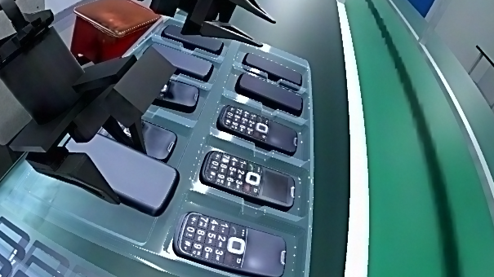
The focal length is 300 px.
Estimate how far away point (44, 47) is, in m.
0.184
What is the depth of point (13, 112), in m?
0.527
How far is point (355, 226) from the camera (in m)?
0.366
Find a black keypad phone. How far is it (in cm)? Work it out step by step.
Position in the image: (246, 185)
Edges: (201, 165), (294, 196)
Span in the image = √((294 − 201)² + (196 − 165)²) = 98 px
True span ≈ 12.0 cm
Distance from the camera = focal length × true span ÷ span in the image = 300 × 12.0 ÷ 98 = 36.7 cm
